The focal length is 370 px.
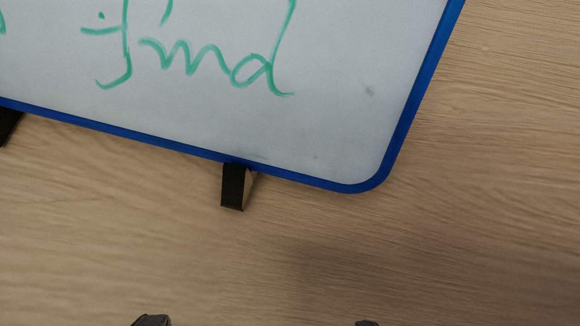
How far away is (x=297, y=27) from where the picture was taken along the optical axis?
14.4cm

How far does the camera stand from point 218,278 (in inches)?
7.42

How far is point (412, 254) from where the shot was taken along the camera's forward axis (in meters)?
0.197

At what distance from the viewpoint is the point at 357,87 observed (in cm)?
15.4

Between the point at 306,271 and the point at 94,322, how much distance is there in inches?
4.20

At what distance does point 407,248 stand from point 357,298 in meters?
0.039

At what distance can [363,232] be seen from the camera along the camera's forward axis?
20.0 centimetres

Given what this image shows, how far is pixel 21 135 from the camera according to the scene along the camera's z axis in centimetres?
21.3

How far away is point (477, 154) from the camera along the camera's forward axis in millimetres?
221

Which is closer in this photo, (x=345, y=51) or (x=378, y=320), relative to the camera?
(x=345, y=51)

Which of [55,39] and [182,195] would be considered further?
[182,195]

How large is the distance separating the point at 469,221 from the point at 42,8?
9.31 inches

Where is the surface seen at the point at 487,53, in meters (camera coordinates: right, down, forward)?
(0.135, -0.075, 0.251)

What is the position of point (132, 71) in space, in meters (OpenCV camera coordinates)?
(-0.073, -0.043, 0.170)

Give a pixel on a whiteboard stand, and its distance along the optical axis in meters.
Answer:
(239, 179), 0.182 meters

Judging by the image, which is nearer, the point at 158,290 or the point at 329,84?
the point at 329,84

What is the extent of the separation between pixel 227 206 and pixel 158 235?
0.040 m

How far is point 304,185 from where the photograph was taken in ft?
0.686
